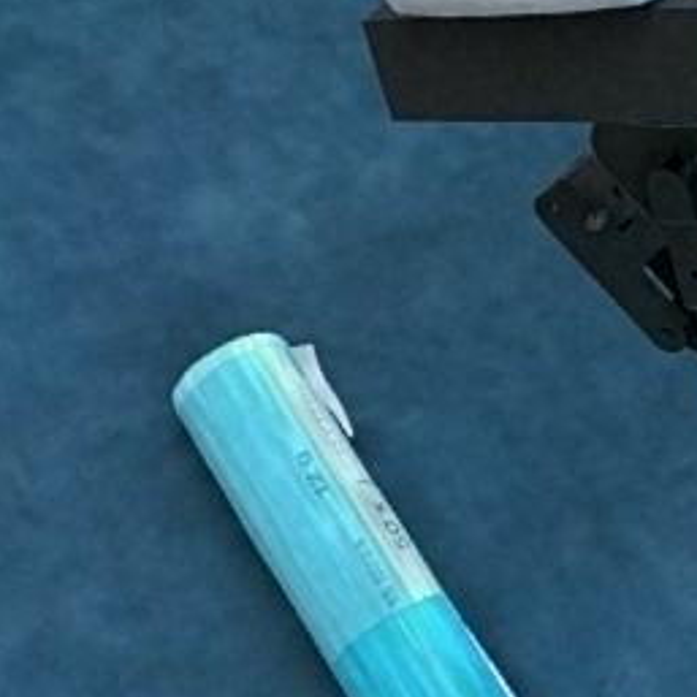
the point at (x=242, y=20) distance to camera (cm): 73
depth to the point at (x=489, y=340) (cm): 66
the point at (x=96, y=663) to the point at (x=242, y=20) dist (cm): 30
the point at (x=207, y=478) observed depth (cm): 62
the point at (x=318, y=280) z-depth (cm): 67
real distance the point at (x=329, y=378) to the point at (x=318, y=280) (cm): 4
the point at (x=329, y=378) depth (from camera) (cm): 64
